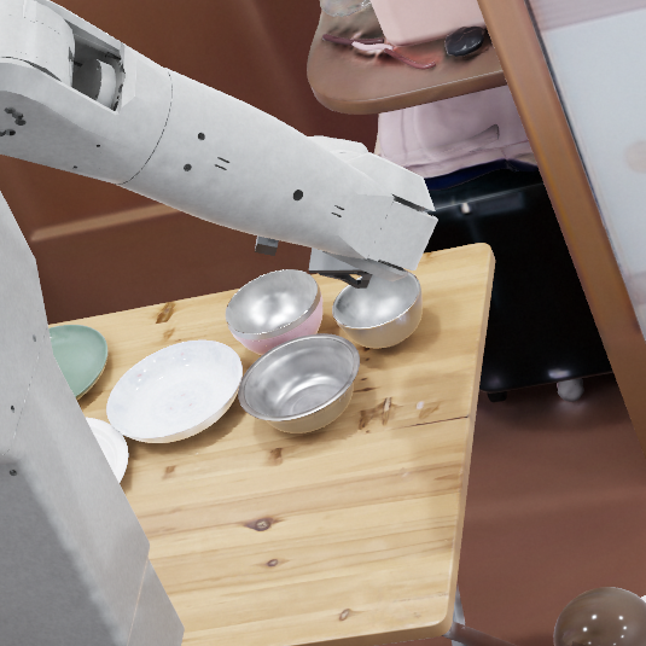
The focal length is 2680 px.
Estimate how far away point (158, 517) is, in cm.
320.6
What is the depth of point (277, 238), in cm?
246.9
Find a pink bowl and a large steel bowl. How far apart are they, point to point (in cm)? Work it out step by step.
Pink bowl: at (287, 309), depth ≈ 340.3 cm
Large steel bowl: at (301, 384), depth ≈ 330.3 cm
Difference in the image plane ≈ 9.0 cm
Depth difference = 340.3 - 330.3 = 10.0 cm
Distance = sqrt(difference in the image plane^2 + depth difference^2) = sqrt(9.0^2 + 10.0^2) = 13.5 cm
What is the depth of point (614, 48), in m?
3.51
